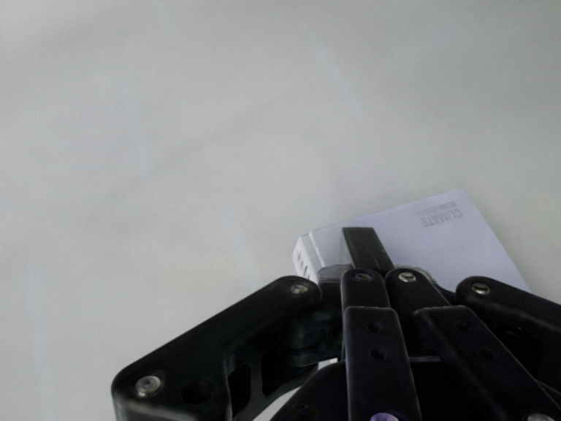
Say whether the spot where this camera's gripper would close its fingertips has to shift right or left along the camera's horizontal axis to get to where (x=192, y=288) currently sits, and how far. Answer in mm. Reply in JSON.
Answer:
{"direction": "left", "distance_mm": 68}

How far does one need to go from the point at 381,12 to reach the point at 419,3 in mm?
30

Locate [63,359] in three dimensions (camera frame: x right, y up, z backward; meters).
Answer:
(-0.090, -0.062, -0.191)

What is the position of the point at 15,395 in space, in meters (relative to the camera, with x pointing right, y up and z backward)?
(-0.105, -0.073, -0.184)

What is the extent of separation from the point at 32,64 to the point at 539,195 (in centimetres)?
29.5

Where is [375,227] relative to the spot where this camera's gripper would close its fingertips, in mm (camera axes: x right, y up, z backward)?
(13, 8, -24)

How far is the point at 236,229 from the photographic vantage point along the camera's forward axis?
0.225 meters

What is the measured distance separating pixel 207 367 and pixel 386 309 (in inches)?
1.65

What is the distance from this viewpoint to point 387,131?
0.849 ft

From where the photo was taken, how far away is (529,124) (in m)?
0.265

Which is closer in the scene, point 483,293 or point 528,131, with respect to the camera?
point 483,293

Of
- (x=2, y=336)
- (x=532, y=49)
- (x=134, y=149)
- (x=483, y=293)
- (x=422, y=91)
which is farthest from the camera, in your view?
(x=532, y=49)

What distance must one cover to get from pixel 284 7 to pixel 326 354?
25.4cm

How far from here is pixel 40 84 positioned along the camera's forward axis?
10.56 inches

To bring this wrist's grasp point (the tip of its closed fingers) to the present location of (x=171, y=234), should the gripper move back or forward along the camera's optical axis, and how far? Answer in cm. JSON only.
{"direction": "forward", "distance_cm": 4.6}

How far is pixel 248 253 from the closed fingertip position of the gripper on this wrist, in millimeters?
61

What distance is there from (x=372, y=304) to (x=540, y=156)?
0.623ft

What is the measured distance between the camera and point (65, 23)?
29.6 centimetres

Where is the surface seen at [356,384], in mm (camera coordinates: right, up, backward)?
(14, -31, -83)

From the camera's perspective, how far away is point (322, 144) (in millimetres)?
253

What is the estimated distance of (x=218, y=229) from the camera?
0.736 feet

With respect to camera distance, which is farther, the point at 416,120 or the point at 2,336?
the point at 416,120

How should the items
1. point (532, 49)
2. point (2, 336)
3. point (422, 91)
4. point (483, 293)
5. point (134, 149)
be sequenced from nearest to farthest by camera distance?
point (483, 293) → point (2, 336) → point (134, 149) → point (422, 91) → point (532, 49)

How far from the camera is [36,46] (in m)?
0.284

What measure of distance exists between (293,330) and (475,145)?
183 mm

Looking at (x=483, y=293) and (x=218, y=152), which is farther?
(x=218, y=152)

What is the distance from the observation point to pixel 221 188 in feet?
0.774
